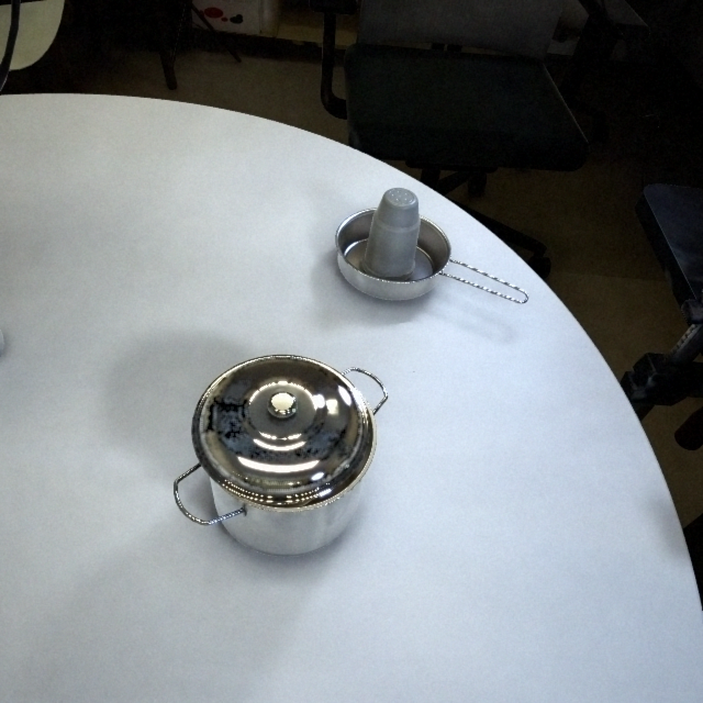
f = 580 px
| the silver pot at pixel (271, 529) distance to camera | 302 mm |
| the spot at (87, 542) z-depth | 330 mm |
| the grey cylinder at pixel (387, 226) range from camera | 454 mm |
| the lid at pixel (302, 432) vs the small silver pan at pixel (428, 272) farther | the small silver pan |
